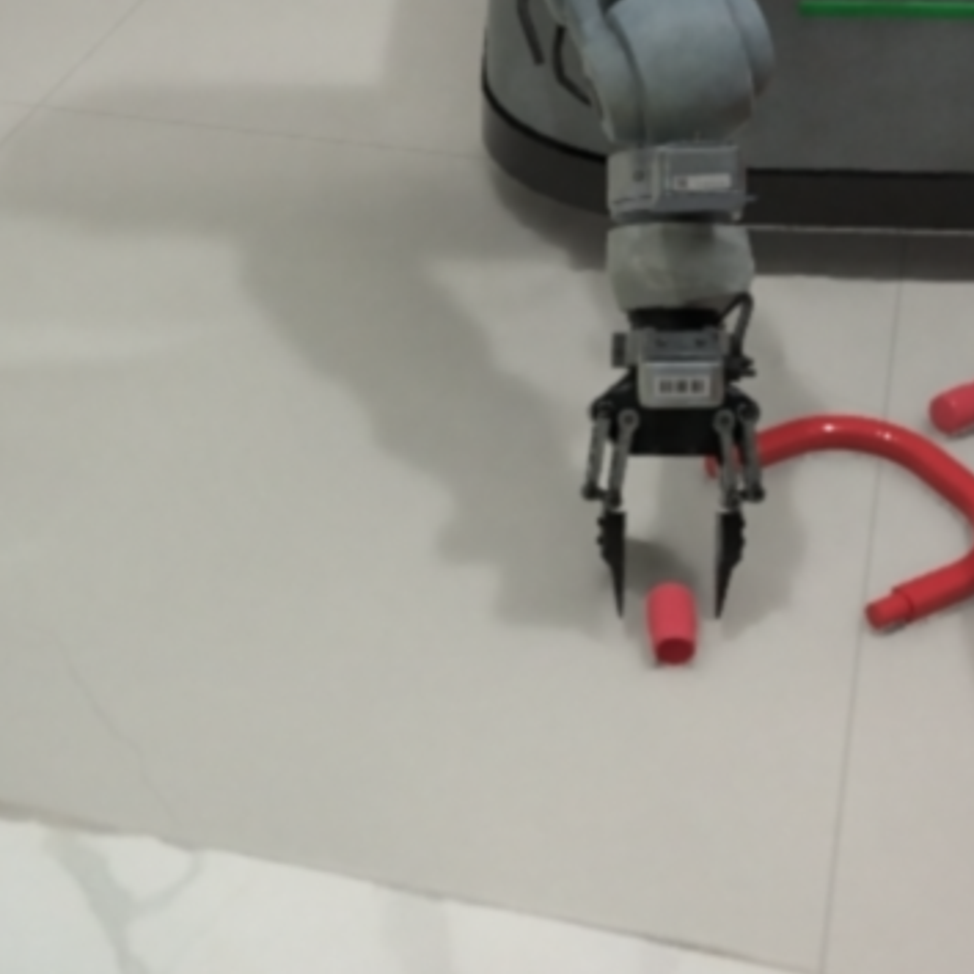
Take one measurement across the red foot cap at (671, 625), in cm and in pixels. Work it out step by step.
Physical size ~ 4.6 cm
Opposite edges: (671, 583), (671, 665)
Size in pixels = 665 - 583 = 82 px
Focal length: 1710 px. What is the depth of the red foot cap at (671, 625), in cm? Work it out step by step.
Depth = focal length * physical size / size in pixels = 1710 * 4.6 / 82 = 95.9 cm
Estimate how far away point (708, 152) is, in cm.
85.6
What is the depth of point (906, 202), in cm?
120.8
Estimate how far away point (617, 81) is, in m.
0.917
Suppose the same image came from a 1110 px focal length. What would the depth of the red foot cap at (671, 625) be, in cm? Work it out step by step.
Depth = focal length * physical size / size in pixels = 1110 * 4.6 / 82 = 62.3 cm
